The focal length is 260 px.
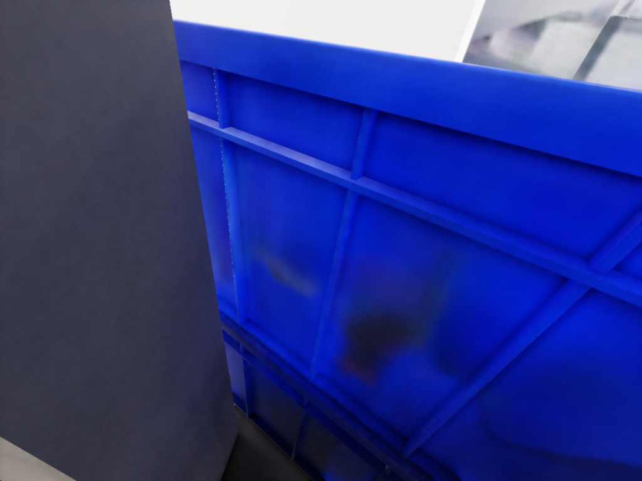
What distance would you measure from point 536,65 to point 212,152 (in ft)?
3.031

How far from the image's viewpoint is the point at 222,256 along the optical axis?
0.283m

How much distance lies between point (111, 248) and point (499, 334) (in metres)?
0.200

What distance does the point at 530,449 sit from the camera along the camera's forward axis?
162 millimetres

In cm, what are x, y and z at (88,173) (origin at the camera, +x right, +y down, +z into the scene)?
(-9.3, -2.7, 10.5)

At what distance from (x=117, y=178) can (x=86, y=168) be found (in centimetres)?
1.5

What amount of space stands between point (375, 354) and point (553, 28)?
943 mm

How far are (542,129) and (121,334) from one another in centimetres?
20.6

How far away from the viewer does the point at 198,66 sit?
0.573 ft

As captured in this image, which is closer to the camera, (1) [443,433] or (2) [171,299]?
(2) [171,299]

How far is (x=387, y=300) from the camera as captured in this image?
174mm

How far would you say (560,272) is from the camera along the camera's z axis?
10.1cm

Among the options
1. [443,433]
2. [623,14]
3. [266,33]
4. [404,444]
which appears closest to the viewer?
[266,33]

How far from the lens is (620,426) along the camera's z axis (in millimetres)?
125

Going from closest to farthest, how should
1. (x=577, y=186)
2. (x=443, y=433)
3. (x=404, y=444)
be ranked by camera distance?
(x=577, y=186) < (x=443, y=433) < (x=404, y=444)

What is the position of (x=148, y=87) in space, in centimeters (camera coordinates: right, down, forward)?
(-8.2, -7.3, 12.5)

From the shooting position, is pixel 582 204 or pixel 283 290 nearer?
pixel 582 204

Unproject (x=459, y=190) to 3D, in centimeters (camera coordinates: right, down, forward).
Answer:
(6.2, -2.3, 11.7)

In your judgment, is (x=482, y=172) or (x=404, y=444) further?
(x=404, y=444)

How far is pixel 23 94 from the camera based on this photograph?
80 millimetres

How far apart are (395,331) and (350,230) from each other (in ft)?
0.263

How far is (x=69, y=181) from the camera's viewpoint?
0.098 meters

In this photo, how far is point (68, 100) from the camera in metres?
0.092
